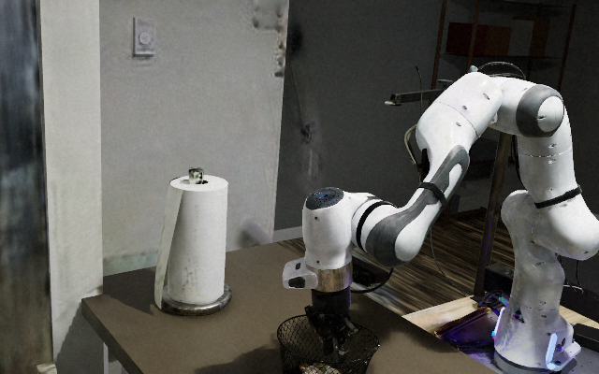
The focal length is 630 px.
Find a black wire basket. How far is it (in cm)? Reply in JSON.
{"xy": [281, 325], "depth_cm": 124.5}
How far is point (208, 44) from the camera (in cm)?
228.7
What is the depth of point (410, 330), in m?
1.48
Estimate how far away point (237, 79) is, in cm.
239.6
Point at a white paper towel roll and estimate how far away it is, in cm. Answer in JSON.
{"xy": [206, 203], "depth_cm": 142.0}
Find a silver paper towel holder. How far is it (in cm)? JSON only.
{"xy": [222, 301], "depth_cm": 150.5}
